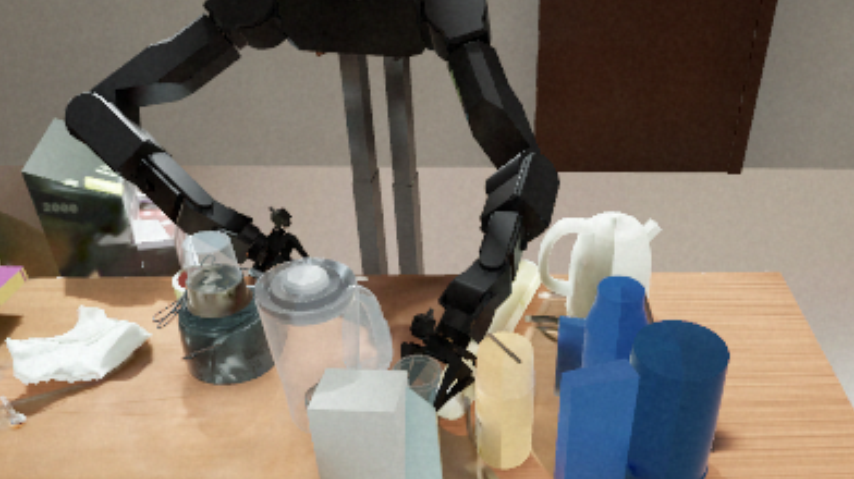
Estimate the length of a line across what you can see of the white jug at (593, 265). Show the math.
True size ≈ 19.9 cm
Opposite edges: (538, 265), (650, 265)
Size in the image = 650 − 538 = 112 px
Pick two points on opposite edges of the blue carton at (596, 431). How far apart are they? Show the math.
True size ≈ 10.4 cm
Opposite edges: (558, 429), (631, 434)
Size in the image = √((631 − 558)² + (434 − 429)²) = 73 px
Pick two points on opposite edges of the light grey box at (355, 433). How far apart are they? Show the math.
True size ≈ 12.3 cm
Opposite edges: (311, 433), (404, 435)
Size in the image = √((404 − 311)² + (435 − 433)²) = 93 px
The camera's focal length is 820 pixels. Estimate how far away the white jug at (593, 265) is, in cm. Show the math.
Depth = focal length × true size / size in the image = 820 × 19.9 / 112 = 145.7 cm
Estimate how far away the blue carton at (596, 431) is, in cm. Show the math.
Depth = focal length × true size / size in the image = 820 × 10.4 / 73 = 116.8 cm
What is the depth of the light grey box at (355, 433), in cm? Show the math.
Depth = focal length × true size / size in the image = 820 × 12.3 / 93 = 108.5 cm
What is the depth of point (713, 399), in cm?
110.8
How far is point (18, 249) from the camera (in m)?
1.754
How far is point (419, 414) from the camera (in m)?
1.155
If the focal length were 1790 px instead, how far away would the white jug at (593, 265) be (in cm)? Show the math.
Depth = focal length × true size / size in the image = 1790 × 19.9 / 112 = 318.0 cm
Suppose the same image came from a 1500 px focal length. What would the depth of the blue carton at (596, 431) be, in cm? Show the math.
Depth = focal length × true size / size in the image = 1500 × 10.4 / 73 = 213.7 cm
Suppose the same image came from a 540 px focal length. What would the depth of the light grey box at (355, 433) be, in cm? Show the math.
Depth = focal length × true size / size in the image = 540 × 12.3 / 93 = 71.4 cm
